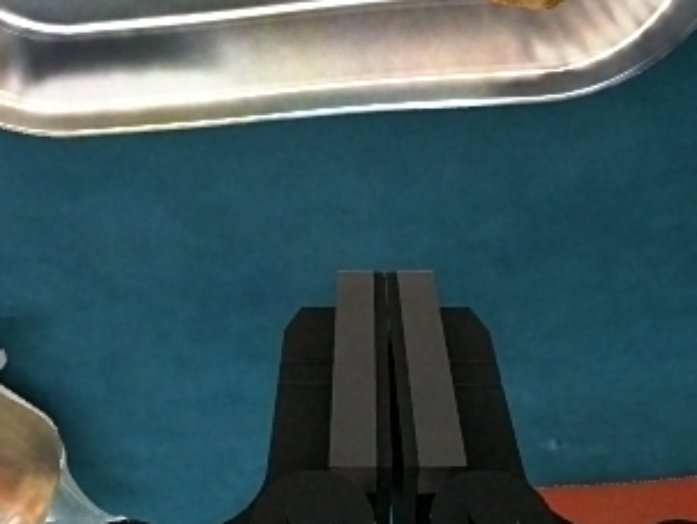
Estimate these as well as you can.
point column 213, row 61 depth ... 7.5 in
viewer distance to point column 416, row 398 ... 3.9 in
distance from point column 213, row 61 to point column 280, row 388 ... 4.3 in
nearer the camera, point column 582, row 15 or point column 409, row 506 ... point column 409, row 506
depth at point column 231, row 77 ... 7.5 in
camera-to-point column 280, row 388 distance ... 4.1 in
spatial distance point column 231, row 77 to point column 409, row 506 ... 4.8 in
